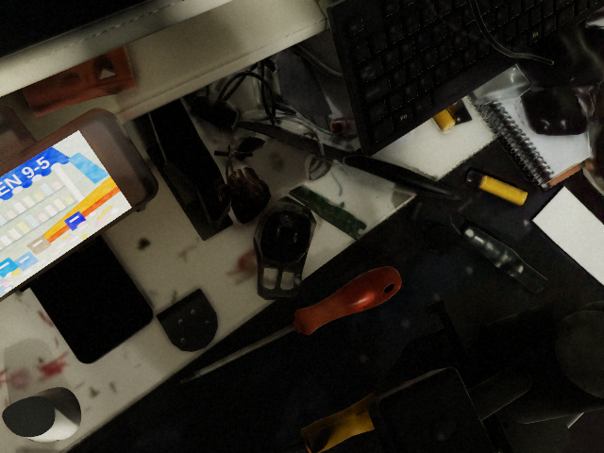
[request] Give the depth of the orange screwdriver @ <370, 294> relative to the camera. Measure in millimetres. Format: JSON
[reply] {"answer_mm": 416}
[request] Camera distance of the white paper strip @ <586, 244>? Measure in millimetres. Format: JSON
[reply] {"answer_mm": 499}
[request] i need the depth for the black handled knife @ <427, 187>
Measure in millimetres. Format: JSON
[reply] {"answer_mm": 481}
